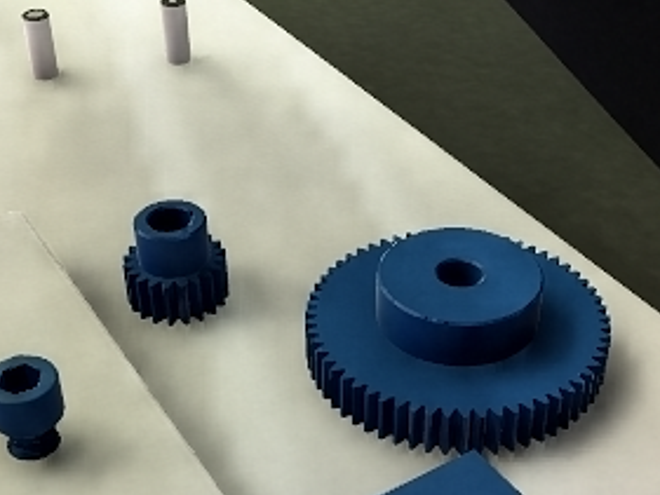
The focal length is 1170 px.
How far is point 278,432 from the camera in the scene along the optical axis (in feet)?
0.740

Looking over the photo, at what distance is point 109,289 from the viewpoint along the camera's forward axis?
26.5cm

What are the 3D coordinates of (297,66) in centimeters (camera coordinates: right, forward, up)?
(-1.0, 35.6, 5.4)

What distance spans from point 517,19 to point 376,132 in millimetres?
101

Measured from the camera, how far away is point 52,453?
0.664ft

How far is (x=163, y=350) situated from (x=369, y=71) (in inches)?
5.92

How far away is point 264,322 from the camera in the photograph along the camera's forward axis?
0.834ft

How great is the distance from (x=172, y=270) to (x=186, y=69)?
0.398 ft

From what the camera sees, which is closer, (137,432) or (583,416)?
(137,432)

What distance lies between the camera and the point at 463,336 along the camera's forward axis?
222 millimetres

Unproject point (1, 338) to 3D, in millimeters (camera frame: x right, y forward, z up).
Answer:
(-64, 229, -18)

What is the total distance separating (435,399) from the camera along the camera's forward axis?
0.218m

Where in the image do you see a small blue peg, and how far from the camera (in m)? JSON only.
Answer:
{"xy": [19, 388], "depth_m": 0.201}

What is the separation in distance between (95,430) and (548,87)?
20.2 centimetres

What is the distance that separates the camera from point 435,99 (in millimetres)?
352

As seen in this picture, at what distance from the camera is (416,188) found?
299 millimetres
